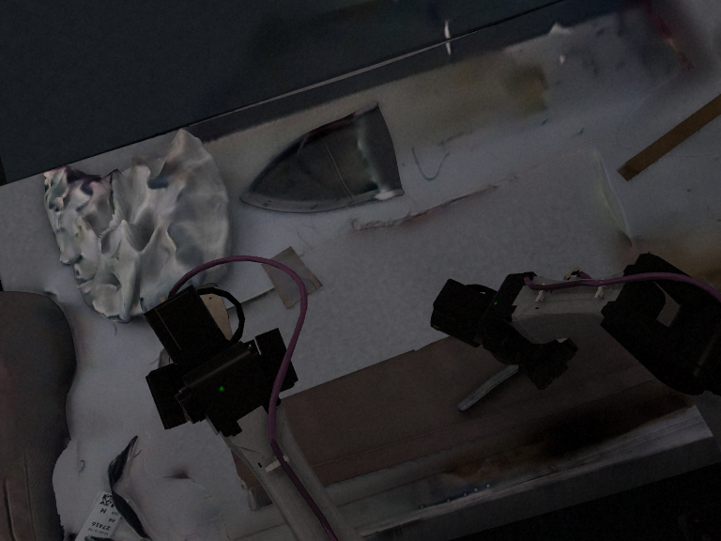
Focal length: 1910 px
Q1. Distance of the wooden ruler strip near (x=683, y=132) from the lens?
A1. Approx. 8.2 feet

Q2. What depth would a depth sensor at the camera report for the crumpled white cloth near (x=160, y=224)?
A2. Approx. 8.0 feet

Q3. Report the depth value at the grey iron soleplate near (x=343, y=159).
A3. Approx. 8.3 feet

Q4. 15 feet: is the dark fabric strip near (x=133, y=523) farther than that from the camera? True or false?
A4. False

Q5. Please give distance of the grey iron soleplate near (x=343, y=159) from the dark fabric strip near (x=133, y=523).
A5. Approx. 1.8 feet

